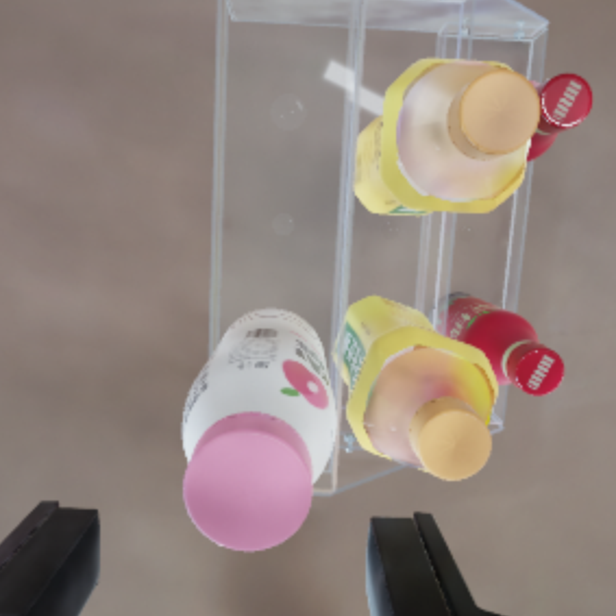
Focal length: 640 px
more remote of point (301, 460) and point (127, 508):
point (127, 508)
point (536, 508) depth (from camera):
561 mm
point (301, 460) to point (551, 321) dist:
413 mm
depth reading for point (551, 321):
540 mm
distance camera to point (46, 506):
151 mm
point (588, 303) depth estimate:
538 mm
